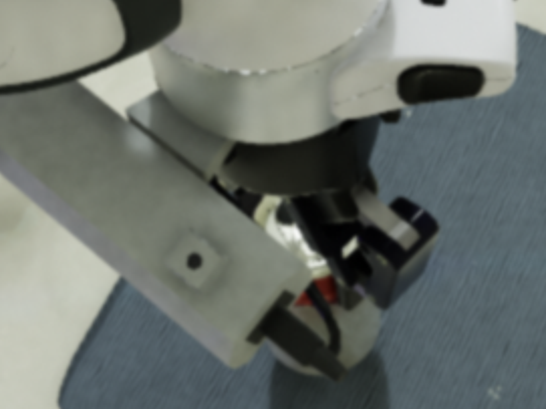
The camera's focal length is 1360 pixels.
The z-distance from the camera to pixel (87,315) is seven hundred eighty-four millimetres.
Between pixel (174,168) and pixel (532,178), the more distant from the lens is pixel (532,178).
Along the optical axis, pixel (216,117) is offset behind pixel (85,35) by seventy-eight millimetres.
From the lens, pixel (208,305) is about four hundred sixty-one millimetres away.
Pixel (196,93) has a depth from the camera of four hundred seventy millimetres.
